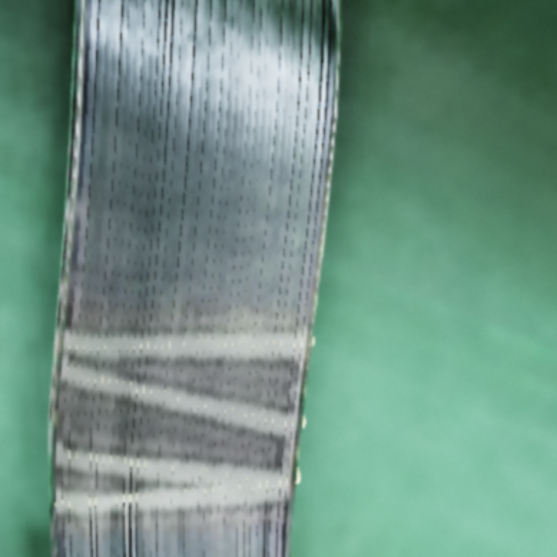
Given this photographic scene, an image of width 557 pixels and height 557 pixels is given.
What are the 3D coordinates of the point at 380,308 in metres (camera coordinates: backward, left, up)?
(-0.130, -0.019, -0.006)

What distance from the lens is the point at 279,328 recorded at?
10.9 centimetres

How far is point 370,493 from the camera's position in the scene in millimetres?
145

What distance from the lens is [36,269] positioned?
11.9 centimetres

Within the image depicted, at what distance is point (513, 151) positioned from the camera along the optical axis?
123mm

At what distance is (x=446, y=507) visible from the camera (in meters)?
0.148

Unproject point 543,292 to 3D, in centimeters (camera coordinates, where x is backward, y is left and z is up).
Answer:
(-13.4, -4.9, -0.3)

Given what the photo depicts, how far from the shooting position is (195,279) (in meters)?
0.105

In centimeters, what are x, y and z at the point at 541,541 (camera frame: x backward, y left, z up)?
(-15.5, -5.6, -5.6)

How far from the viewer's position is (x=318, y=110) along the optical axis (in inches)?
4.01

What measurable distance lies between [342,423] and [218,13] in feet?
0.267

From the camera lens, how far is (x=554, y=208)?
0.421ft

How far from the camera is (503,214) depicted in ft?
0.418
